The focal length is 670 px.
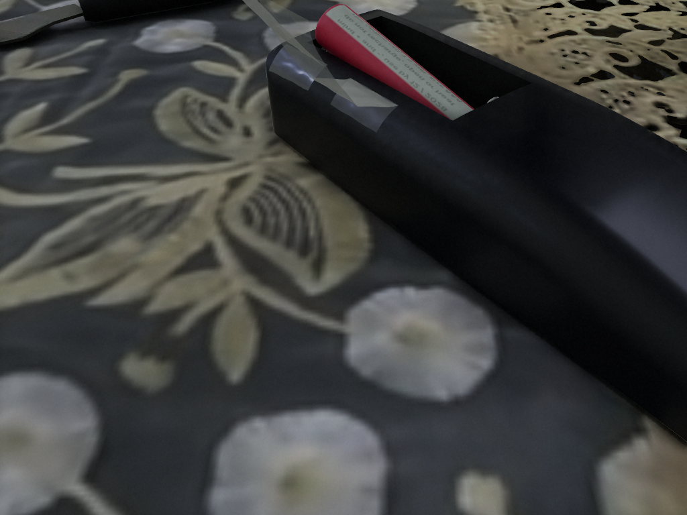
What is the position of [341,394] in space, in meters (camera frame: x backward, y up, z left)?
(-0.108, -0.022, 0.000)

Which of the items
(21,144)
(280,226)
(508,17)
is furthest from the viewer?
(508,17)

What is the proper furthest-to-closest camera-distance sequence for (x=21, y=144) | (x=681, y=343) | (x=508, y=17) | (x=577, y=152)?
1. (x=508, y=17)
2. (x=21, y=144)
3. (x=577, y=152)
4. (x=681, y=343)

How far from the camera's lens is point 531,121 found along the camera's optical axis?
0.402 ft

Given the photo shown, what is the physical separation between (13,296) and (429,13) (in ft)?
0.52

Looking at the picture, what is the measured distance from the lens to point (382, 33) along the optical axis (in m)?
0.17

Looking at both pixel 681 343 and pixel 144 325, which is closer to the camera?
pixel 681 343

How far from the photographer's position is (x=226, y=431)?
0.10 metres

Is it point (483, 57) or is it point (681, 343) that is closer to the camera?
point (681, 343)

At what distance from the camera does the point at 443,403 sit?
0.11m

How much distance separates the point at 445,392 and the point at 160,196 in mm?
80

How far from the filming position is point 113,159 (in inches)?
6.38

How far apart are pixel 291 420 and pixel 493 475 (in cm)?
3.1

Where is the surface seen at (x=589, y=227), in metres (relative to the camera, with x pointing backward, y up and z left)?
(-0.104, 0.005, -0.038)

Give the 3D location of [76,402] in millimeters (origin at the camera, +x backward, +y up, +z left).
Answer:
(-109, -24, 43)

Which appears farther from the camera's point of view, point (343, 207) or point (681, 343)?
point (343, 207)

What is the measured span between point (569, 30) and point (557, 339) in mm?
139

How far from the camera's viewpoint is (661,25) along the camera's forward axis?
20.6 cm

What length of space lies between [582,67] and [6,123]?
0.518 feet

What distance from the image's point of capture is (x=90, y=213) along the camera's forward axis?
147mm

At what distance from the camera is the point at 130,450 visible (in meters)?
0.10

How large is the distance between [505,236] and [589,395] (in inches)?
1.12

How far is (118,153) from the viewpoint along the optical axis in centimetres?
16.4
